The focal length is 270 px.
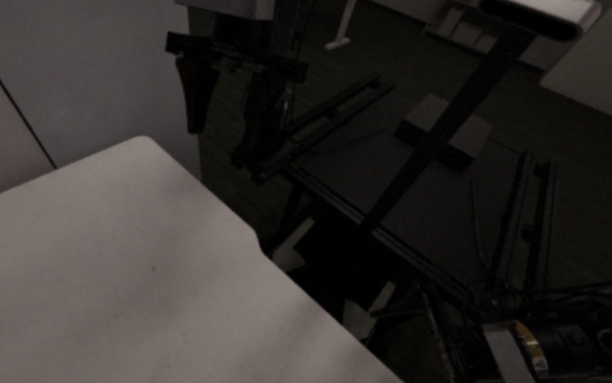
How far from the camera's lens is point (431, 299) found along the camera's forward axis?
1.251ft

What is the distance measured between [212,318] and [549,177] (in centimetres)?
105.9

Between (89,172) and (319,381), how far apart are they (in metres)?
0.61

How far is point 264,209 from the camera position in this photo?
1502 mm

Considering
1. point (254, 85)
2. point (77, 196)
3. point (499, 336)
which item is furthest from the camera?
point (77, 196)

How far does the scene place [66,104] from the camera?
1.597 feet

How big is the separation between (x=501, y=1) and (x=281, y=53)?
1.119 ft

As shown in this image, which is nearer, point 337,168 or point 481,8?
point 481,8

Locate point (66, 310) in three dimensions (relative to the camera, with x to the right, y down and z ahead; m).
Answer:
(-0.376, 0.184, 0.378)

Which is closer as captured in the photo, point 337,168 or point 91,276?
point 91,276

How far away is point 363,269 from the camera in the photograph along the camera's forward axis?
1027 millimetres

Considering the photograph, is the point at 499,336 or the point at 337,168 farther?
the point at 337,168

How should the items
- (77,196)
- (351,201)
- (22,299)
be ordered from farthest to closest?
1. (351,201)
2. (77,196)
3. (22,299)

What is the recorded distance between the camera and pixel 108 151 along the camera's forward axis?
57.8 centimetres

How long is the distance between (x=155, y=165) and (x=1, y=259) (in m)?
0.30

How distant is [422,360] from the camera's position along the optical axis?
123.8 cm

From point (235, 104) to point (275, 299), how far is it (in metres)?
1.89

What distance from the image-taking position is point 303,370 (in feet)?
1.40

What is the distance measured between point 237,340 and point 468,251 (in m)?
0.55

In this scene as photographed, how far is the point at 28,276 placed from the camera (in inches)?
15.29

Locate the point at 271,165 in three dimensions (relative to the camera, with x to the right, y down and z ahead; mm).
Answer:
(-90, -63, 630)

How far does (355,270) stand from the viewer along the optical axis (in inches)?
41.44

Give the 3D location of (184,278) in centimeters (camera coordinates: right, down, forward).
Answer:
(-22.2, 15.4, 45.7)
